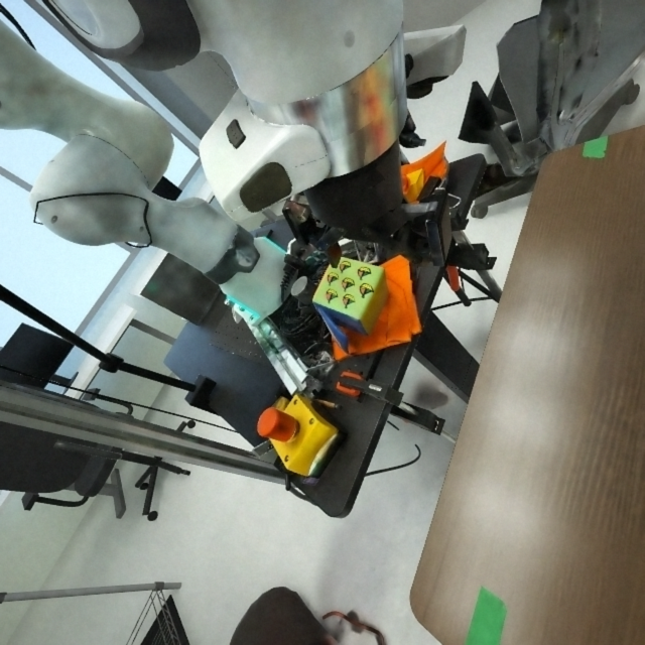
[request] Please compute the straight-line distance between the yellow box located at (308, 428) and the colourful cube located at (343, 289).
(a) 10.2 cm
(b) 18.4 cm
[reply] b
[request] Looking at the picture, what's the actual width of the yellow box located at (308, 428)?
(a) 2.6 cm
(b) 5.4 cm
(c) 11.2 cm
[reply] c
